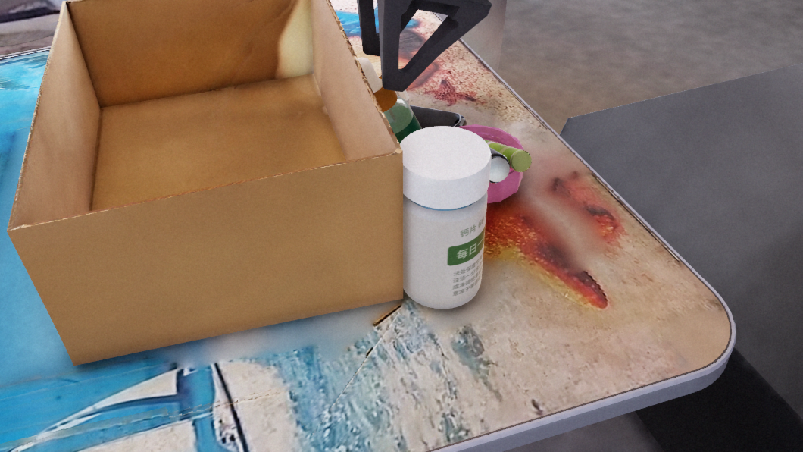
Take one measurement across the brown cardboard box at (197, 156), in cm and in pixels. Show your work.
True size ≈ 21.4 cm
Edges: (15, 194), (387, 118)
Apparent size = √((387 - 15)² + (194 - 118)²) = 380 px
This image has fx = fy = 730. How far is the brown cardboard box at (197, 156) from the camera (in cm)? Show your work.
Depth = focal length · true size / apparent size = 730 · 21.4 / 380 = 41.1 cm
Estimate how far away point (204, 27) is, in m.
0.63
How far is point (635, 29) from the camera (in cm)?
163.8
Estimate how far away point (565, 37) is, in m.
1.64
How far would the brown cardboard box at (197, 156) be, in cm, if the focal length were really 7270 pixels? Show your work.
Depth = focal length · true size / apparent size = 7270 · 21.4 / 380 = 409.4 cm
